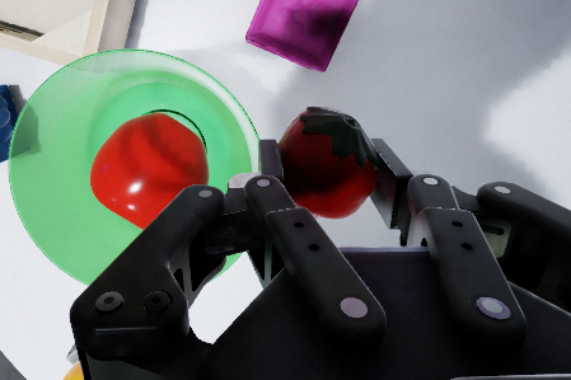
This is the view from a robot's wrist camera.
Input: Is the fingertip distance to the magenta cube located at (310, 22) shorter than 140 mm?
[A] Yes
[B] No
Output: A
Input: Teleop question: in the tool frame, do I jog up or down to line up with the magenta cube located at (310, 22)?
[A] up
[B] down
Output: A
